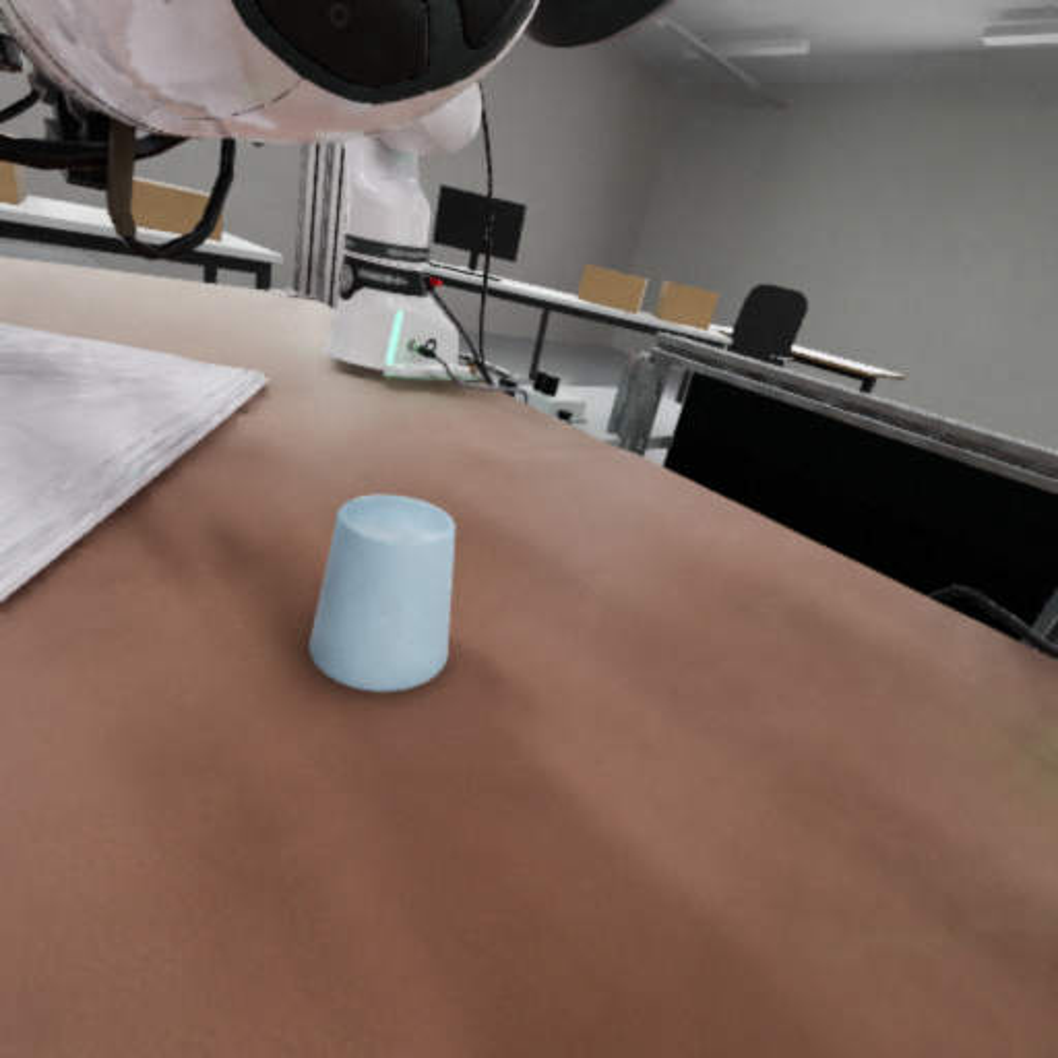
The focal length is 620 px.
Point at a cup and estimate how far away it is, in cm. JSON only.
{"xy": [352, 643], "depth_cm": 30.5}
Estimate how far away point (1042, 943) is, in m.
0.264
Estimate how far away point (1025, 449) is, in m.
0.692
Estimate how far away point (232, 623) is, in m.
0.339
